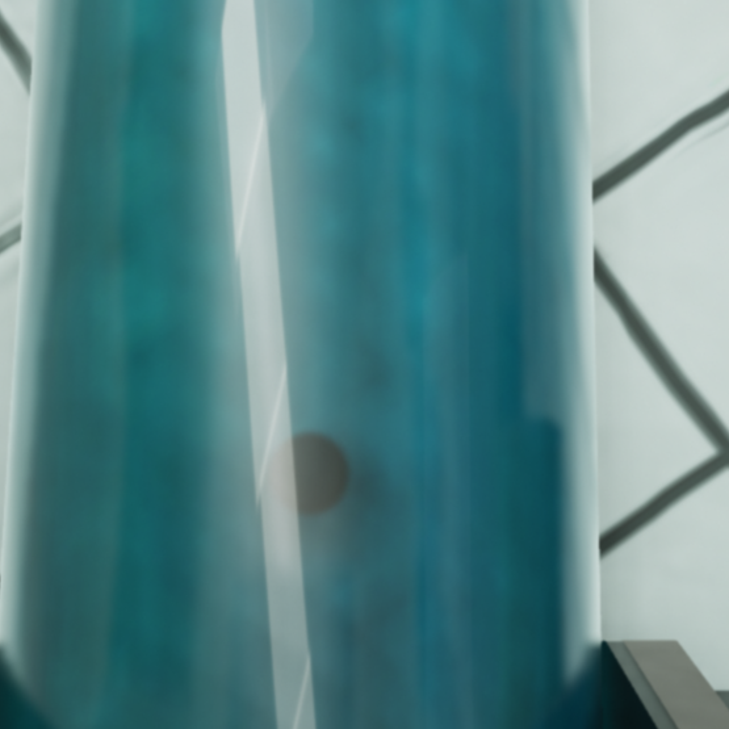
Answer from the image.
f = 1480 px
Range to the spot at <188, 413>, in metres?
Approx. 0.111 metres
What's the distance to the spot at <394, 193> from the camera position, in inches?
Approx. 4.6 inches
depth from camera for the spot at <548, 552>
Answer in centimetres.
Approx. 11.8 centimetres
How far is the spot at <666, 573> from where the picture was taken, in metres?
Approx. 0.183 metres
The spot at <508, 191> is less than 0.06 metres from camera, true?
No
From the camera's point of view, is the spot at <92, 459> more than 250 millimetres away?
No
